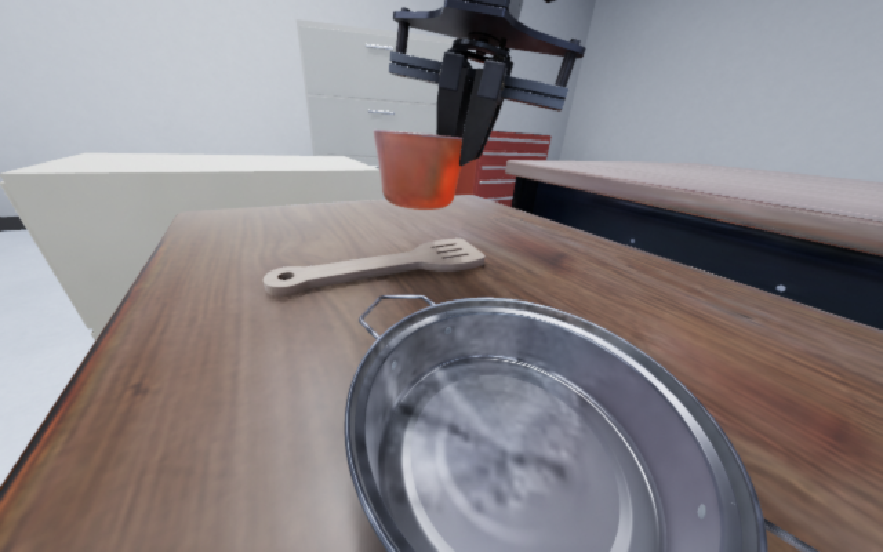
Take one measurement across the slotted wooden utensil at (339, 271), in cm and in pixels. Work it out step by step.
Physical size ≈ 15.1 cm
Edges: (263, 282), (478, 251)
Apparent size = sqrt((478 - 263)^2 + (282 - 251)^2) = 217 px
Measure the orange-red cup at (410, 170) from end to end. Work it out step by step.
Physical size ≈ 4.9 cm
Edges: (379, 167), (459, 175)
Apparent size = sqrt((459 - 379)^2 + (175 - 167)^2) = 80 px
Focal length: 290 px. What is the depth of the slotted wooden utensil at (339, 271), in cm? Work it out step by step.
Depth = focal length * physical size / apparent size = 290 * 15.1 / 217 = 20.2 cm
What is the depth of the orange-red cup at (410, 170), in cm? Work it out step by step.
Depth = focal length * physical size / apparent size = 290 * 4.9 / 80 = 17.8 cm
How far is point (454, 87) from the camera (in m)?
0.15
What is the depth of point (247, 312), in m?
0.16
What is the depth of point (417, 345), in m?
0.11
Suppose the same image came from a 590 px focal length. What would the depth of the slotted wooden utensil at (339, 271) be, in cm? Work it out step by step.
Depth = focal length * physical size / apparent size = 590 * 15.1 / 217 = 41.1 cm
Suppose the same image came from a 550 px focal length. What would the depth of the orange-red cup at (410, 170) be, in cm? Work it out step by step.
Depth = focal length * physical size / apparent size = 550 * 4.9 / 80 = 33.7 cm
